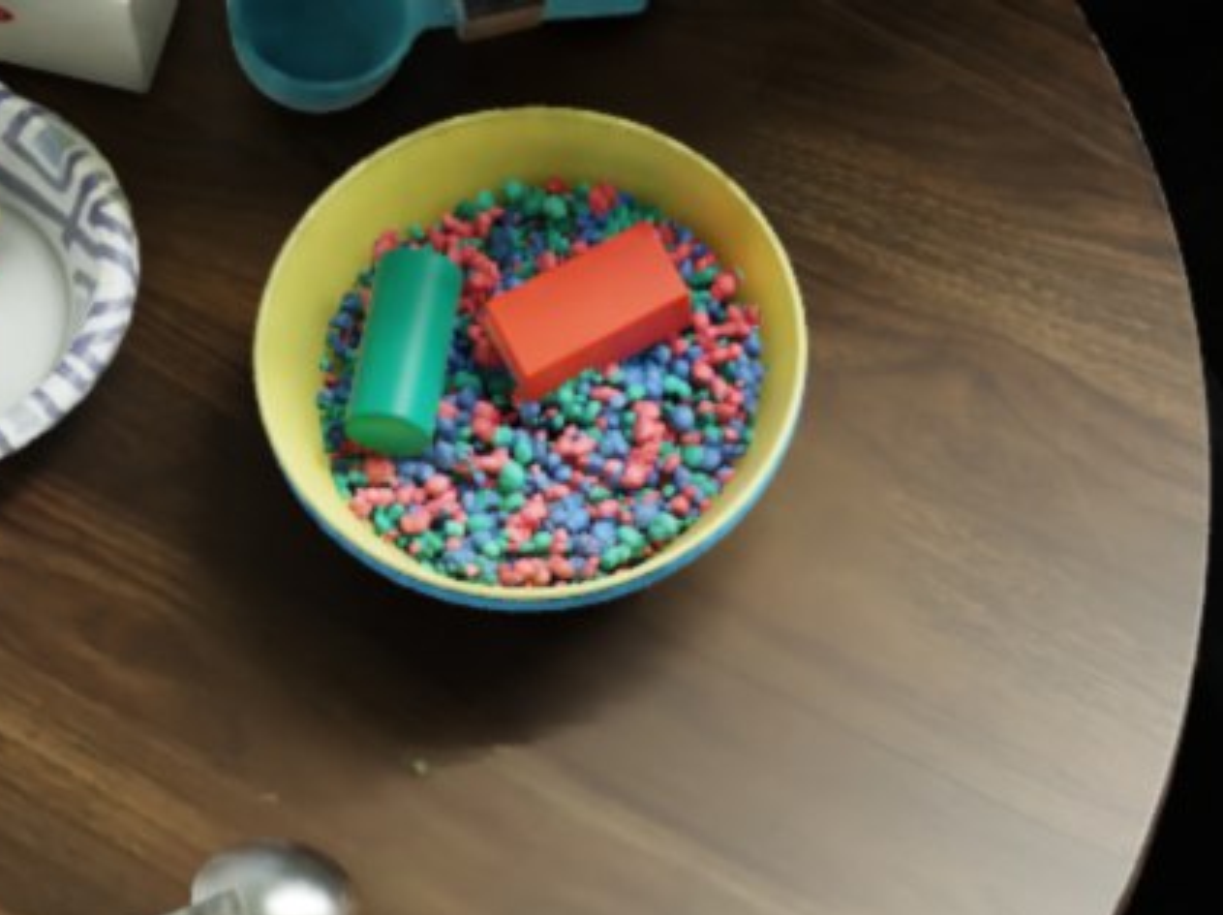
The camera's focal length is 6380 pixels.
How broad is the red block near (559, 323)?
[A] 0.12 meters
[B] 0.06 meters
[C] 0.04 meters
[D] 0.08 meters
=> [C] 0.04 meters
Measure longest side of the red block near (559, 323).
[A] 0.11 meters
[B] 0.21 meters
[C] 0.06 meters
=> [C] 0.06 meters
